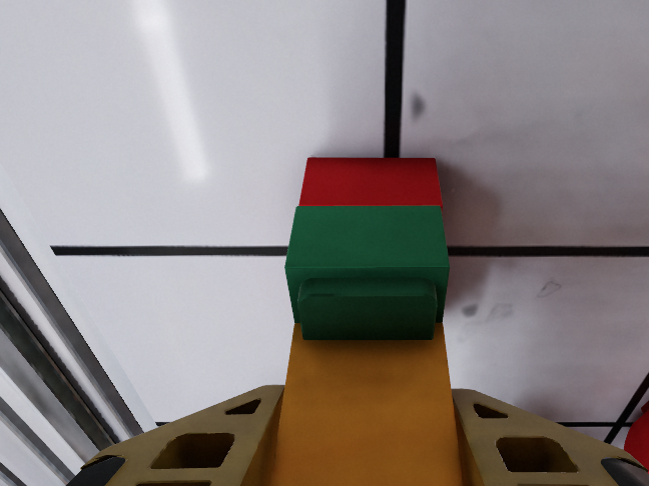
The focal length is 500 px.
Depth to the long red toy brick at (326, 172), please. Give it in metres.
0.120
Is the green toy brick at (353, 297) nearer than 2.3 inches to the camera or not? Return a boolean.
False
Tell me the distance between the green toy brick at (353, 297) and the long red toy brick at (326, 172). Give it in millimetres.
38
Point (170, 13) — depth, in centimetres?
10.7
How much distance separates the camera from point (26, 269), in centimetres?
20.1
